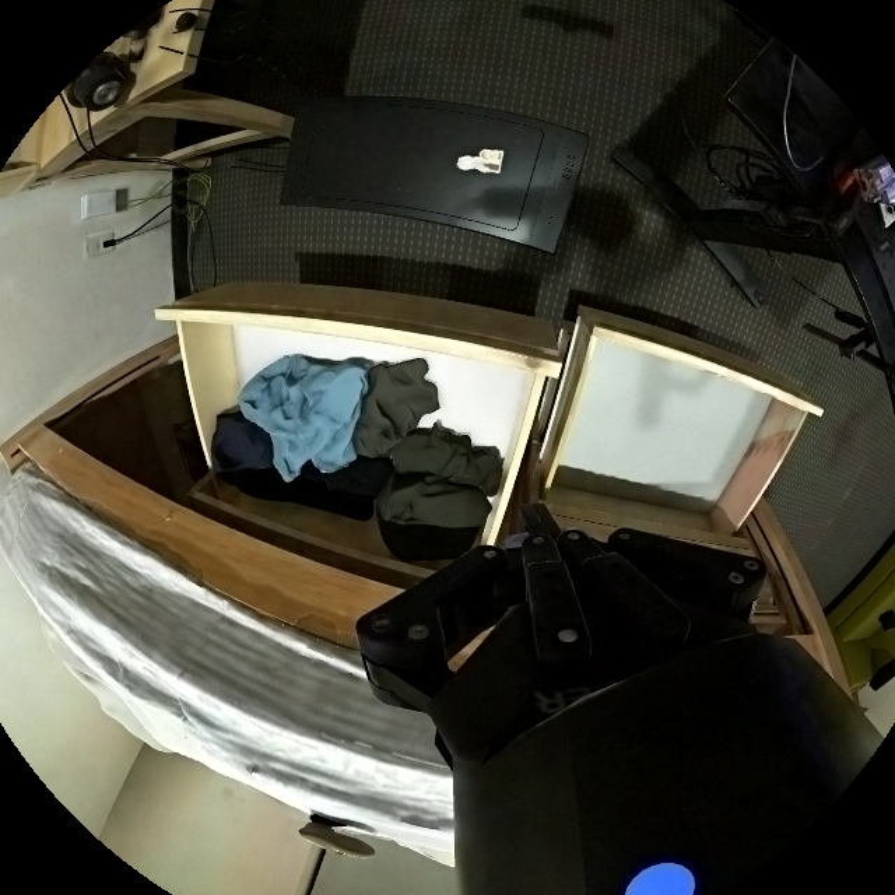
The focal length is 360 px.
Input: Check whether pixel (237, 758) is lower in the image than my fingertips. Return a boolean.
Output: True
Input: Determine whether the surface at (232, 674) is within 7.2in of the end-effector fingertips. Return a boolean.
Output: False
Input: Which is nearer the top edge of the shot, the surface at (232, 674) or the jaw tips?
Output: The jaw tips
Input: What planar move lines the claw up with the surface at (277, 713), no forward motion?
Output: Left: 9.0in, down: 10.9in
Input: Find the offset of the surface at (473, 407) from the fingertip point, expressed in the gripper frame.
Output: Left: 0.2in, up: 0.4in, forward: 17.6in
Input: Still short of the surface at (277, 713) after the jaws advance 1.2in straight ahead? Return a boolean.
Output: True
